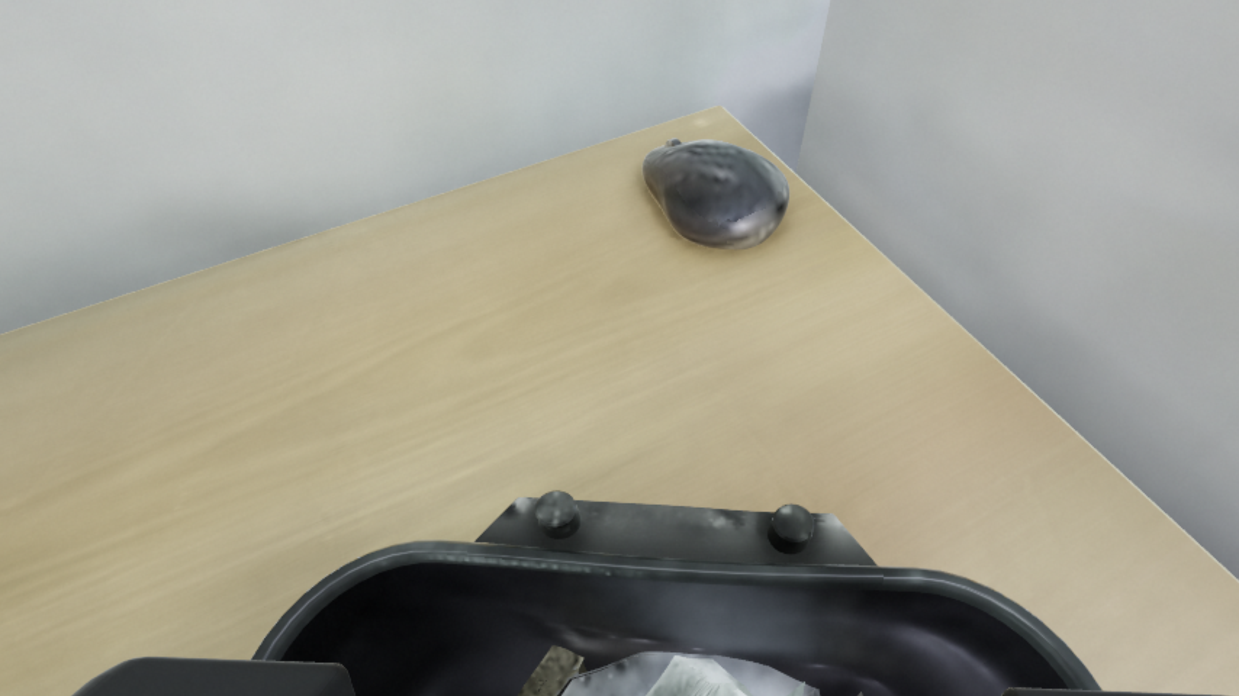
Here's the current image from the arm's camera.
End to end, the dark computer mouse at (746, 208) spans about 11.5 centimetres.
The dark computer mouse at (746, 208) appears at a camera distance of 43.2 centimetres.
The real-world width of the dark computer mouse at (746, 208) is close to 7.6 centimetres.
